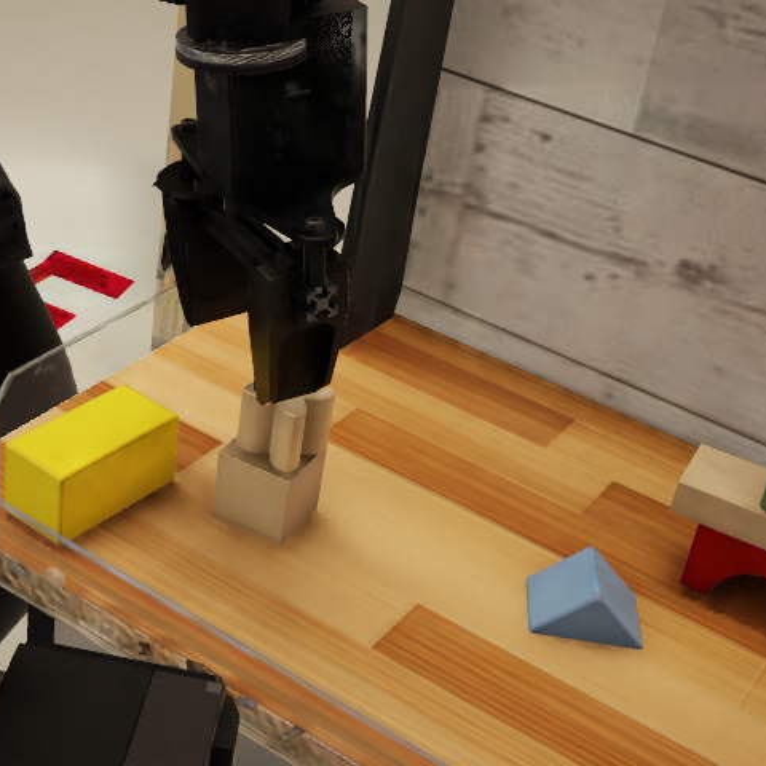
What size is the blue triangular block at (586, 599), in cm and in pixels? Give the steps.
Actual size ≈ 4.0 cm
Endpoints: (526, 603), (635, 597)
Size in pixels = √((635 − 526)² + (603 − 597)²) = 109 px
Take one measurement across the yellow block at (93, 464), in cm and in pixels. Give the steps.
Actual size ≈ 4.1 cm
Endpoints: (67, 411), (118, 512)
Size in pixels = √((118 − 67)² + (512 − 411)²) = 113 px
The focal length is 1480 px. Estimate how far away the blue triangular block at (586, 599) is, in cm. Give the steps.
Distance = focal length × actual size ÷ size in pixels = 1480 × 4.0 ÷ 109 = 54.3 cm
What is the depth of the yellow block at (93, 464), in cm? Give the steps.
Distance = focal length × actual size ÷ size in pixels = 1480 × 4.1 ÷ 113 = 53.7 cm
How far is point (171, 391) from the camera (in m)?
0.611
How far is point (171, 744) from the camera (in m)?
0.236
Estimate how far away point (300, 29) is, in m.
0.431
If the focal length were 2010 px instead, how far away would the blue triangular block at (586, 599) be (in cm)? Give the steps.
Distance = focal length × actual size ÷ size in pixels = 2010 × 4.0 ÷ 109 = 73.8 cm
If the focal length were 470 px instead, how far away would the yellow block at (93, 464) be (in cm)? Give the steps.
Distance = focal length × actual size ÷ size in pixels = 470 × 4.1 ÷ 113 = 17.1 cm
